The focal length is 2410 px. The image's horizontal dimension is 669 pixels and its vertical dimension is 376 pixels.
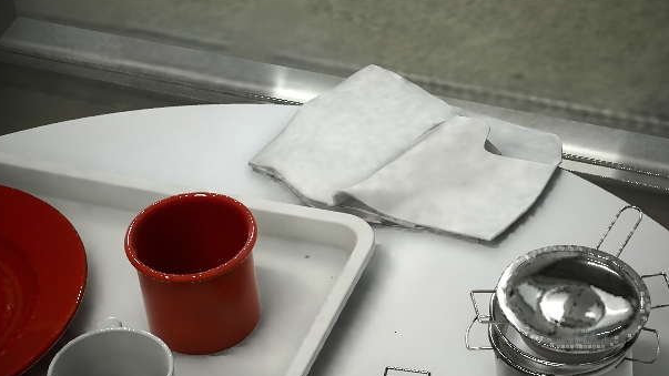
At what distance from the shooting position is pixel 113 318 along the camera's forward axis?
1.590 m

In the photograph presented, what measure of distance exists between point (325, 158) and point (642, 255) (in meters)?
0.250

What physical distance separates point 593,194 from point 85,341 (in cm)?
42.2

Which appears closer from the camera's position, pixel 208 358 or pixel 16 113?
pixel 208 358

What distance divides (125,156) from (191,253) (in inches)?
6.97

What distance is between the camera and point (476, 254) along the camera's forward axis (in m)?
1.736

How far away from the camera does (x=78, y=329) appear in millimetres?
1707

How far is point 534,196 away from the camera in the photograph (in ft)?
5.786

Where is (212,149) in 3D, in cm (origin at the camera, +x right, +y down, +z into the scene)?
(-9.4, -3.0, 186.1)

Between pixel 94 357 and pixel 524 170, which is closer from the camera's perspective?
pixel 94 357

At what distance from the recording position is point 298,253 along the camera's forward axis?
5.728 ft

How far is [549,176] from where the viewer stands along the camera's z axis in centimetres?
178.0

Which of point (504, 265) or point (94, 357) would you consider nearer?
point (94, 357)

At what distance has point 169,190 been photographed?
70.11 inches

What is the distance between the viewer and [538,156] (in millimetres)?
1803

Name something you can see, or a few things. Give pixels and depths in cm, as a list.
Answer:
- red mug (192, 314): 164.4 cm
- white towel (342, 145): 180.6 cm
- metal cooking pot (580, 357): 153.5 cm

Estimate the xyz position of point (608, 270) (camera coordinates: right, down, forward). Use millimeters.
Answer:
(179, 54, 1578)

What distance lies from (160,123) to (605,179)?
1.091m
